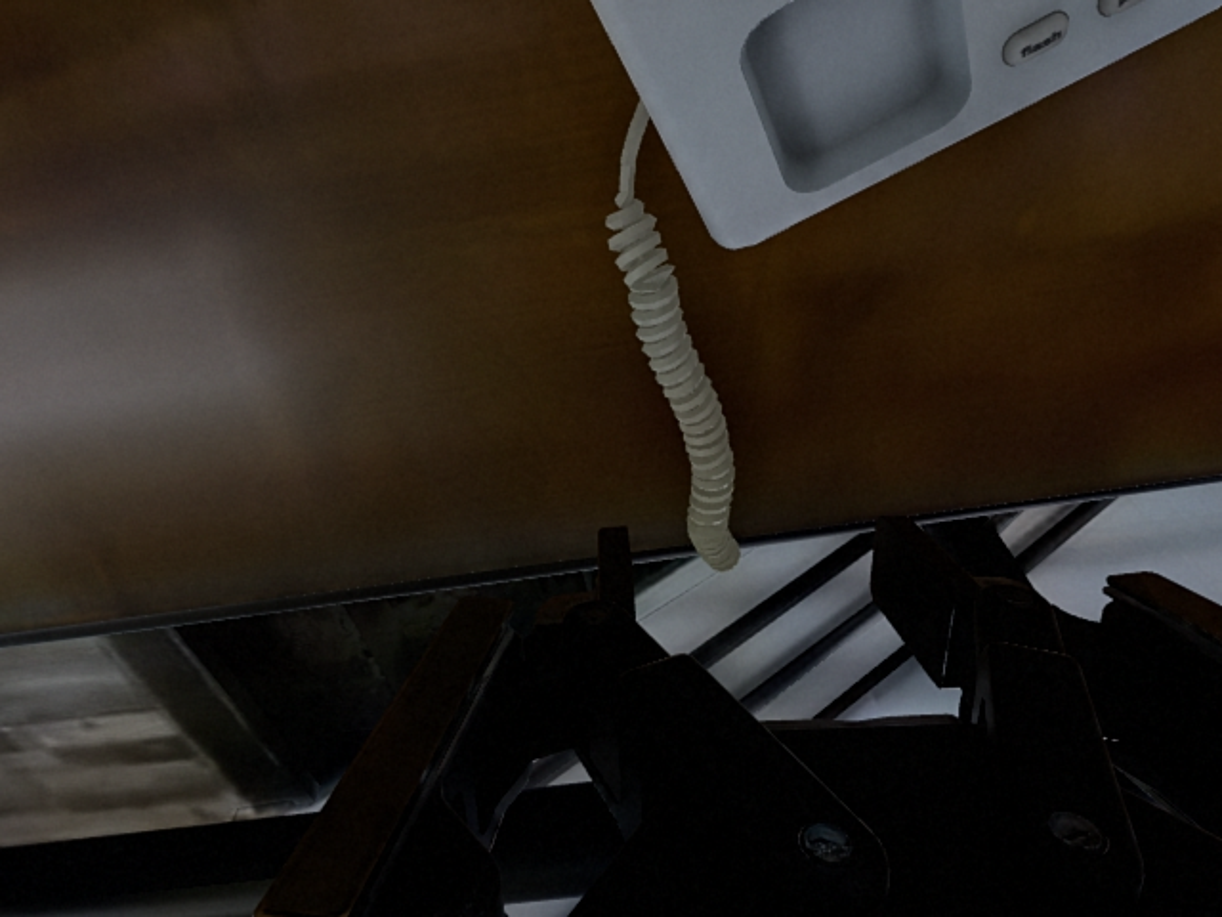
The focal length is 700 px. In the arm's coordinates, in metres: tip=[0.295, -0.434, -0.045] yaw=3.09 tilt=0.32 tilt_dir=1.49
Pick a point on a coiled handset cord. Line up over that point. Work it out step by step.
Coiled handset cord: at (701, 442)
Spot straight below the gripper: (720, 445)
Error right in the image ~ -0.006 m
Error up in the image ~ 0.002 m
Image right, in the arm's axes = (cos(yaw), sin(yaw)) = (cos(3.09), sin(3.09)) = (-0.999, 0.052)
Image up, in the arm's axes = (-sin(yaw), cos(yaw)) = (-0.052, -0.999)
Move = error right * image right + error up * image up = -0.006 * (-0.999, 0.052) + 0.002 * (-0.052, -0.999) = (0.006, -0.002) m
Target = tip + move = (0.295, -0.434) + (0.006, -0.002) = (0.301, -0.436) m
Distance to move = sqrt(0.006**2 + (-0.002)**2) = 0.006 m
Lined up before the move (within 0.02 m)? 0.006 < 0.02, so yes
